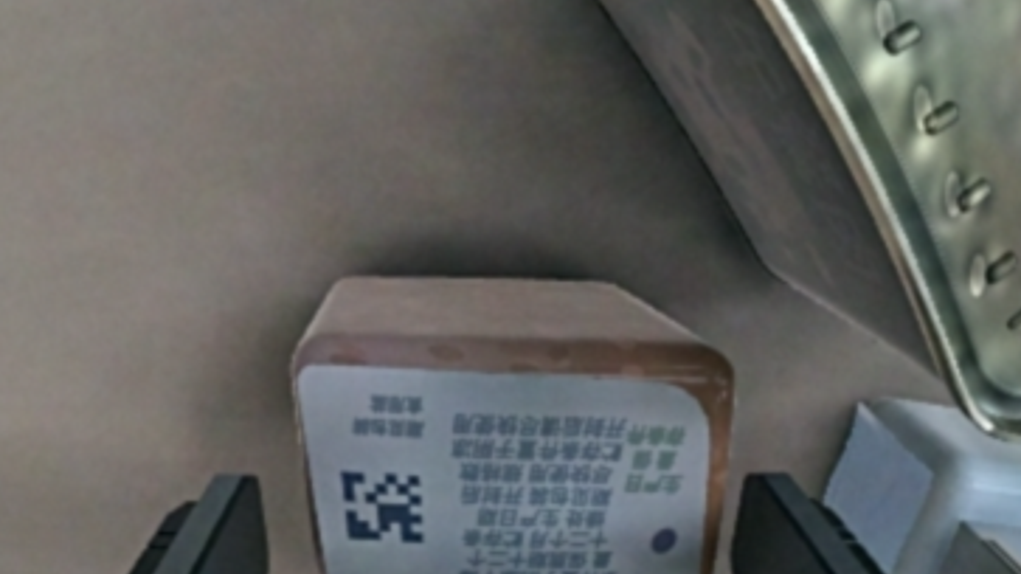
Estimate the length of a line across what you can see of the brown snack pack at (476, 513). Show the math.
Real size ≈ 6.7 cm
Opposite edges: (309, 513), (722, 513)
Apparent size = 722 - 309 = 413 px
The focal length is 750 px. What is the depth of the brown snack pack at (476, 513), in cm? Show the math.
Distance = focal length · real size / apparent size = 750 · 6.7 / 413 = 12.2 cm
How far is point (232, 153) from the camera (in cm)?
14.8
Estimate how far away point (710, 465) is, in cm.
11.4
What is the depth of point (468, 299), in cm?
13.5
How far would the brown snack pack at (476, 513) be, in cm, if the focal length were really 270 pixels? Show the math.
Distance = focal length · real size / apparent size = 270 · 6.7 / 413 = 4.4 cm
